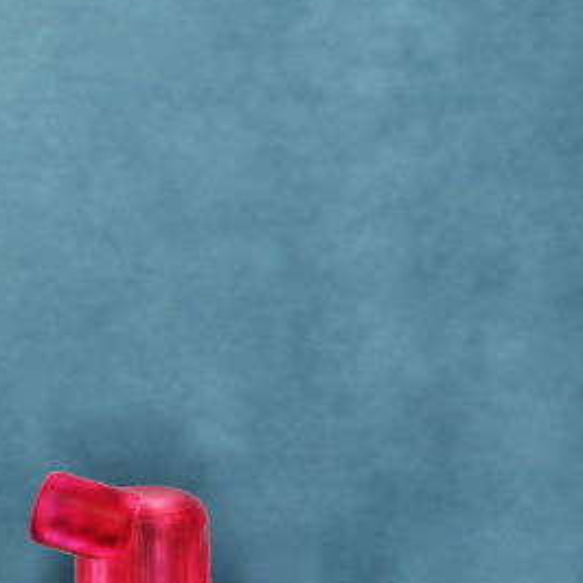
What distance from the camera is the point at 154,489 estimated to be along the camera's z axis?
15.4 centimetres

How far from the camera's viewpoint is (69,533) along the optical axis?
0.135 m

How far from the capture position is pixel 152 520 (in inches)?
5.44

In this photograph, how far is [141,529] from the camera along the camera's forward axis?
0.137 m

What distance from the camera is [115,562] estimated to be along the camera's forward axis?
13.6cm

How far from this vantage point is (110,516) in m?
0.136

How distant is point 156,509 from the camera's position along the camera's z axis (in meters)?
0.140

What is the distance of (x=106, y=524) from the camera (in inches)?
5.33

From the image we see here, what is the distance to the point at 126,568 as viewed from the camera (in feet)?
0.445
